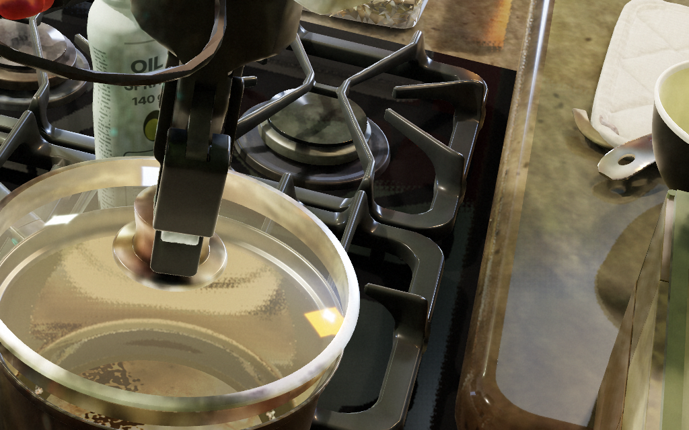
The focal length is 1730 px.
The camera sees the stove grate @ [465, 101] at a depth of 127.9 cm.
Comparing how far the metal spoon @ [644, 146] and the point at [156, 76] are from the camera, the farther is the metal spoon @ [644, 146].
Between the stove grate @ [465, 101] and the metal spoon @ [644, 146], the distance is 29.6 cm.
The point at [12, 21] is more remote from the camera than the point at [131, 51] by 27.9 cm.
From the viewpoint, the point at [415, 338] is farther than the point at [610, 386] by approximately 27.7 cm.
